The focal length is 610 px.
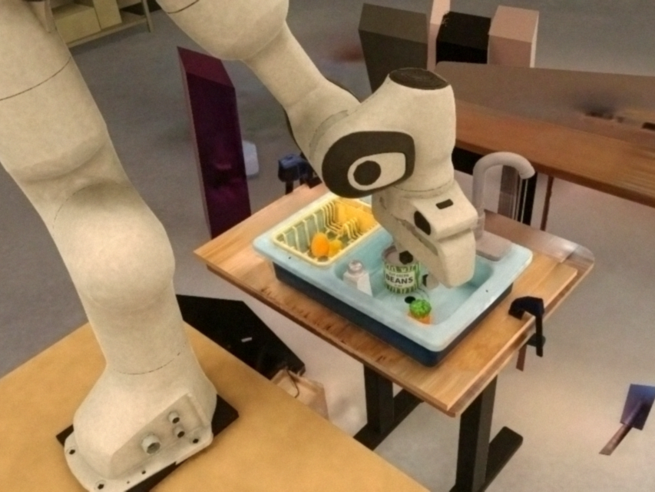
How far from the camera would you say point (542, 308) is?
0.952 metres

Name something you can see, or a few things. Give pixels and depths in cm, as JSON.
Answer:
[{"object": "yellow dish rack", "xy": [349, 215], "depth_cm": 112.8}, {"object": "blue clamp", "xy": [287, 165], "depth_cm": 128.9}]

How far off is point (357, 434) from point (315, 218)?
2.374 feet

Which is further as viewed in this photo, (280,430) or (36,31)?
(280,430)

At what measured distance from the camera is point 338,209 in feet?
3.744

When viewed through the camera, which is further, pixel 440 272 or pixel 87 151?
pixel 440 272

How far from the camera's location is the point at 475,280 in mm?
1003

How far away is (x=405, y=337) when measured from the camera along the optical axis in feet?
2.976

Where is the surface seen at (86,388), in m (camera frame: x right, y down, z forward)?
(-0.382, 0.226, 0.966)

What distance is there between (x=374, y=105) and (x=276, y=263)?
41.1 centimetres

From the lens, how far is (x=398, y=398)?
1666 millimetres

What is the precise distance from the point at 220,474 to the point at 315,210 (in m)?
0.488

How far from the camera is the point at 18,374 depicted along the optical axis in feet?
3.287

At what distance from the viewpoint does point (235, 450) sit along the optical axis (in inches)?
33.64

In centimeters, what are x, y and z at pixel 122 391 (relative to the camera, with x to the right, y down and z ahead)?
(-26.8, 19.0, 79.7)

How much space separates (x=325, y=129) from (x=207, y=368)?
1.538 feet

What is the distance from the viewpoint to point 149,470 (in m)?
0.819

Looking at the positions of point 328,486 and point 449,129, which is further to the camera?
point 328,486
